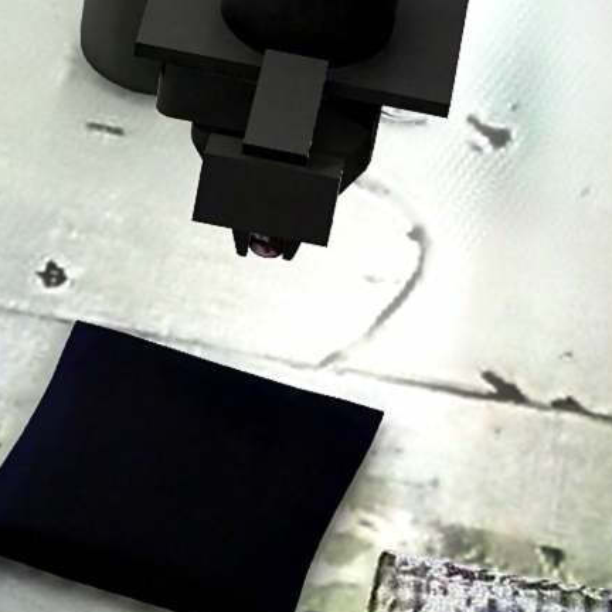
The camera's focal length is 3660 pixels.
the spot at pixel (72, 408) camera depth ... 4.0ft
camera depth of the spot at pixel (218, 206) ... 3.6ft
the spot at pixel (587, 24) camera depth ... 4.8ft
